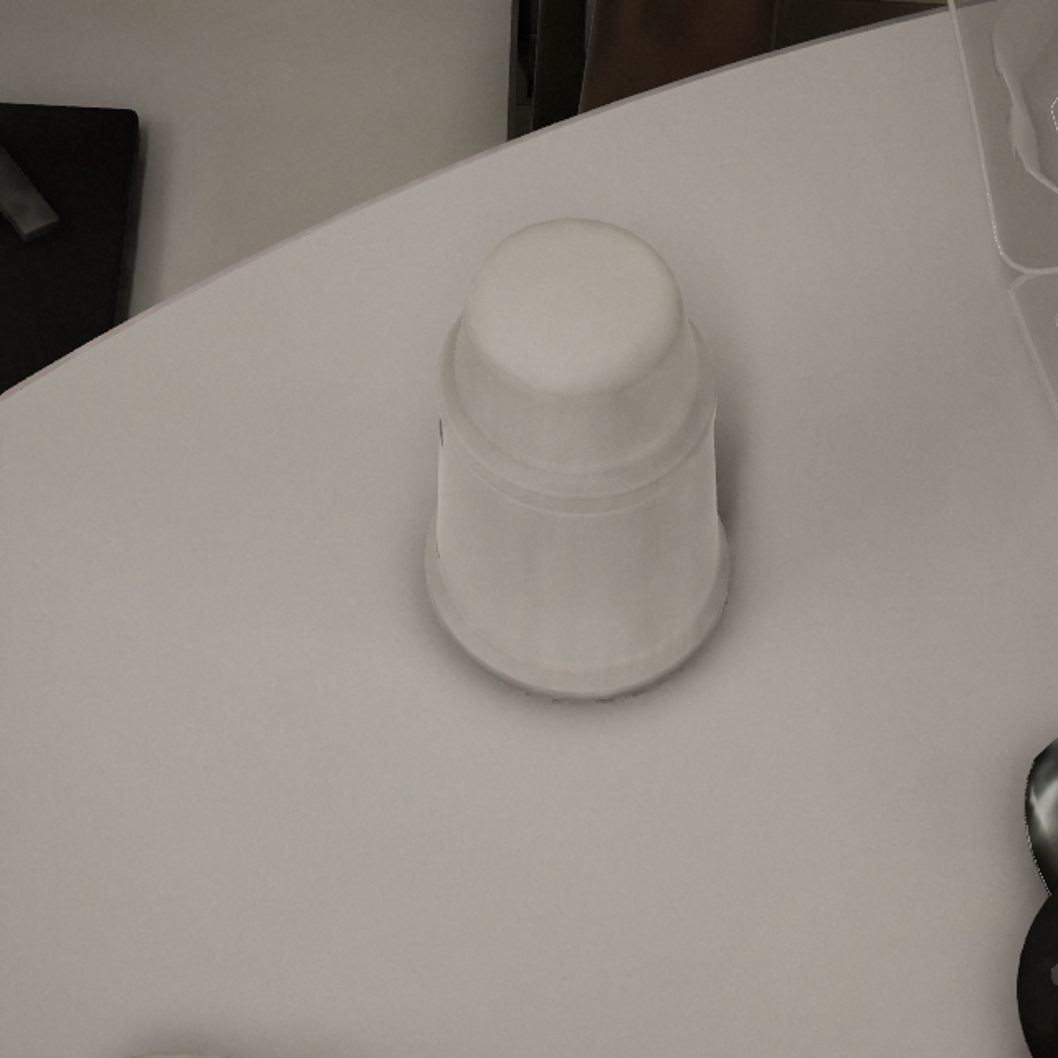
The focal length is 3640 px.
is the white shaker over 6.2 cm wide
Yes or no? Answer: no
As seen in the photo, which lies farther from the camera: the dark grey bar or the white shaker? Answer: dark grey bar
